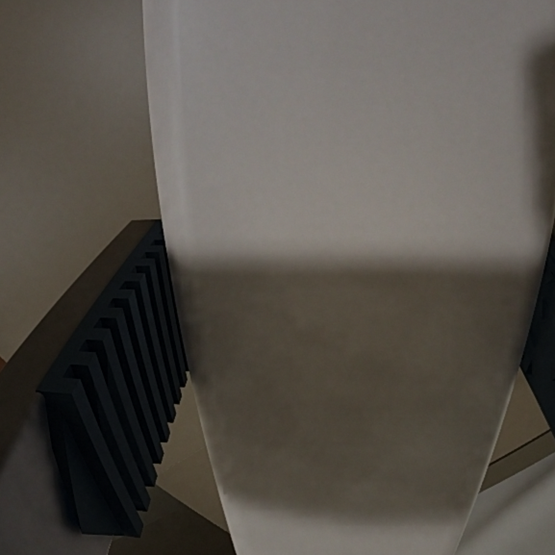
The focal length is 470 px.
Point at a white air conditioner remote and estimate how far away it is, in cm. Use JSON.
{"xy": [353, 228], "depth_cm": 5.6}
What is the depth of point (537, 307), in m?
0.071
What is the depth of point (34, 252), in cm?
16.7
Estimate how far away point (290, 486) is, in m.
0.081
